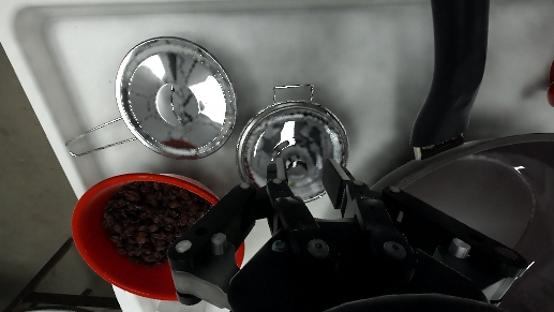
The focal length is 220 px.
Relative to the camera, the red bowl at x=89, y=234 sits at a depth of 200 millimeters.
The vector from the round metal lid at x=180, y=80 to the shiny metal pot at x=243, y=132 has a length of 64 millimeters.
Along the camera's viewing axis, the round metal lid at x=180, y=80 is 173 millimeters out.
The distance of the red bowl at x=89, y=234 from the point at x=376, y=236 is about 256 millimeters.
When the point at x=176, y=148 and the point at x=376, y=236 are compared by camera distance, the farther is the point at x=176, y=148.
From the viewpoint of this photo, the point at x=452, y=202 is 265 millimeters away.
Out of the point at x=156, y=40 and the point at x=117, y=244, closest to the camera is the point at x=156, y=40.
